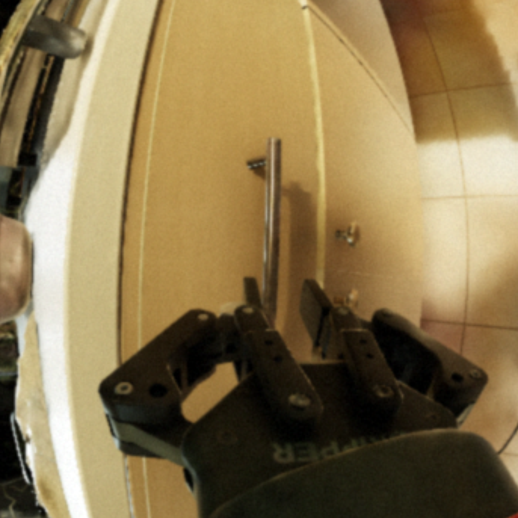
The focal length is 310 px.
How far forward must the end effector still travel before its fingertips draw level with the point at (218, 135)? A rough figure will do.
Approximately 9 centimetres
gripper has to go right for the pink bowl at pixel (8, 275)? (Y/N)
N
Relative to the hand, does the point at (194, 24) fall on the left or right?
Left
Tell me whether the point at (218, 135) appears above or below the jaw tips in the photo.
Above
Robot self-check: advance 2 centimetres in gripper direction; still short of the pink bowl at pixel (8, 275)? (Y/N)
Y
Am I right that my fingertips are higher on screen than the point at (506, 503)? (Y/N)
Y
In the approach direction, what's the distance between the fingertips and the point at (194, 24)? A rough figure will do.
Approximately 11 centimetres
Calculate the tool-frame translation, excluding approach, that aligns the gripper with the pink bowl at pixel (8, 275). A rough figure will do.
22 centimetres left and 1 centimetre down
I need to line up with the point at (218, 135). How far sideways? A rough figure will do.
3 centimetres left
